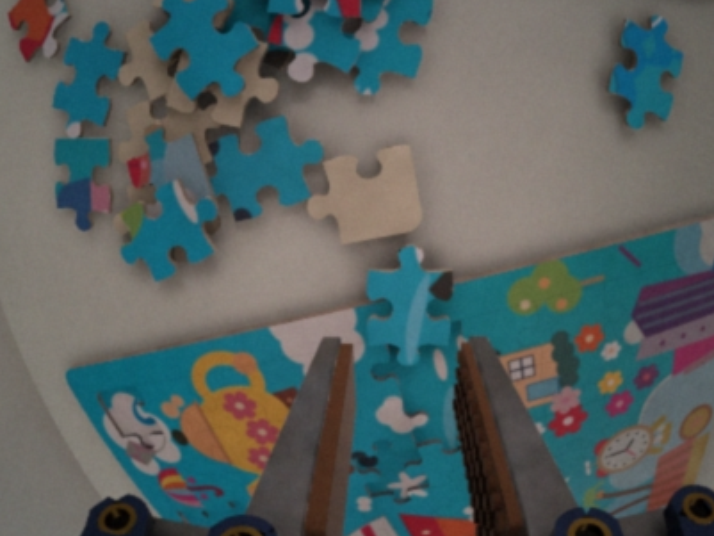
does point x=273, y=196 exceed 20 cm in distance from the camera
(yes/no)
No.
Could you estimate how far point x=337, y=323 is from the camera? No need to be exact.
15 cm.
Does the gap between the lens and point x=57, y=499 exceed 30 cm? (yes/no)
No.
